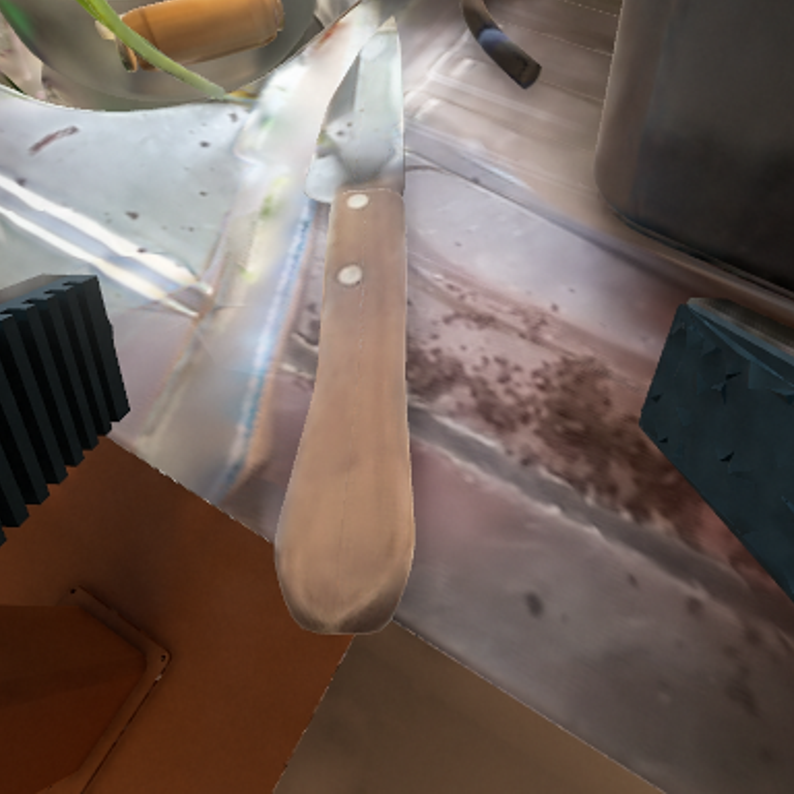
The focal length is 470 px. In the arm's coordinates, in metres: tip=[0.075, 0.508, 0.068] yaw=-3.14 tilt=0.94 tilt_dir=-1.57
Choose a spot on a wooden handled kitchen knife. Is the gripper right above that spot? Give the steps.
Wooden handled kitchen knife: at (346, 476)
Where the gripper would land: (378, 423)
Gap right in the picture ≈ -0.007 m
Gap up in the picture ≈ -0.012 m
Picture right, in the arm's axes = (cos(yaw), sin(yaw)) = (cos(-3.14), sin(-3.14)) = (-1.000, -0.002)
Picture up, in the arm's axes = (-sin(yaw), cos(yaw)) = (0.002, -1.000)
Move = gap right · picture right + gap up · picture up = -0.007 · (-1.000, -0.002) + (-0.012) · (0.002, -1.000) = (0.007, 0.012) m
Target = tip + move = (0.075, 0.508) + (0.007, 0.012) = (0.082, 0.520) m
Distance to move = √(0.007² + 0.012²) = 0.014 m
Lined up (within 0.02 m)? 0.014 < 0.02, so yes
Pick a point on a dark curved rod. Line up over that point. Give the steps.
Dark curved rod: at (513, 65)
Where the gripper would land: (378, 423)
Gap right in the picture ≈ 0.049 m
Gap up in the picture ≈ 0.165 m
Picture right, in the arm's axes = (cos(yaw), sin(yaw)) = (cos(-3.14), sin(-3.14)) = (-1.000, -0.002)
Picture up, in the arm's axes = (-sin(yaw), cos(yaw)) = (0.002, -1.000)
Move = gap right · picture right + gap up · picture up = 0.049 · (-1.000, -0.002) + 0.165 · (0.002, -1.000) = (-0.049, -0.165) m
Target = tip + move = (0.075, 0.508) + (-0.049, -0.165) = (0.026, 0.343) m
Distance to move = √((-0.049)² + (-0.165)²) = 0.172 m
Lined up already (within 0.02 m)? 0.172 ≥ 0.02, so no
